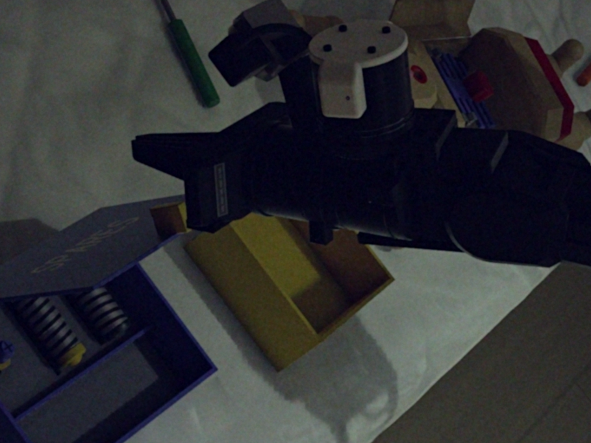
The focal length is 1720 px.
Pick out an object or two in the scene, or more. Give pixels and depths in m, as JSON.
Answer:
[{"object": "hook", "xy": [587, 74], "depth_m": 1.925}, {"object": "spring", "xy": [41, 322], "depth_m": 1.234}]

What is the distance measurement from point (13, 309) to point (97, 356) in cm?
7.5

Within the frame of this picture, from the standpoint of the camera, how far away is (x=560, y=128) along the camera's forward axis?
1717 mm

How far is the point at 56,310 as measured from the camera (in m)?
1.243

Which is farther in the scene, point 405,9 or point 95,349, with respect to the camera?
point 405,9

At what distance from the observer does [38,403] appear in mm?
1204

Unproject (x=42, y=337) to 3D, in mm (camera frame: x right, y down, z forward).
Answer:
(-182, 84, 1238)

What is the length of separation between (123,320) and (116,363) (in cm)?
3.3

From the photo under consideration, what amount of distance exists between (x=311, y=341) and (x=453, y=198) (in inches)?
15.81

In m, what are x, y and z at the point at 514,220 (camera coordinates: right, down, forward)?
(0.124, 0.000, 0.973)

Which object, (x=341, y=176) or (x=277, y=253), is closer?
(x=341, y=176)

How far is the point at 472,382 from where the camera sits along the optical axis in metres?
2.505

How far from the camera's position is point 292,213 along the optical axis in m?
1.051

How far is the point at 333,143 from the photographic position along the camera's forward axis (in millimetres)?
1000

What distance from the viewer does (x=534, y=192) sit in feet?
3.182

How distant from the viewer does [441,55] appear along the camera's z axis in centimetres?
166.1

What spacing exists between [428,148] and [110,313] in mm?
376

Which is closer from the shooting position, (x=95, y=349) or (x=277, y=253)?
(x=95, y=349)
